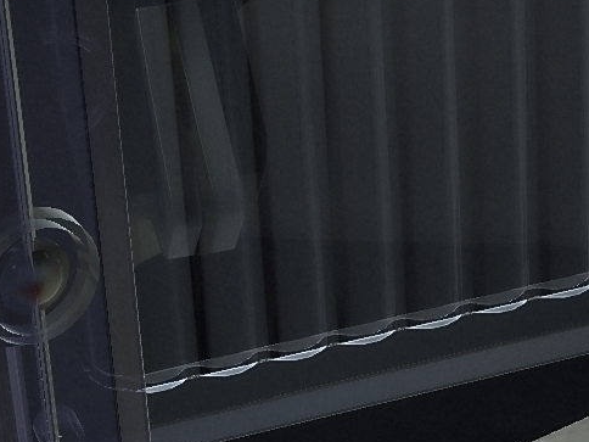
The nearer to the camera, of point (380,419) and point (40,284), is point (40,284).
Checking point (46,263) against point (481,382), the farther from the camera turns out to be point (481,382).
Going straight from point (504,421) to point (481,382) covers 0.06 m.
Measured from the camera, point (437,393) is 1.98 m away.
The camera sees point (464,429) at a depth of 1.94 m.
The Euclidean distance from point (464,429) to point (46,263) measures 1.63 m.
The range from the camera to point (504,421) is 1.94 m.
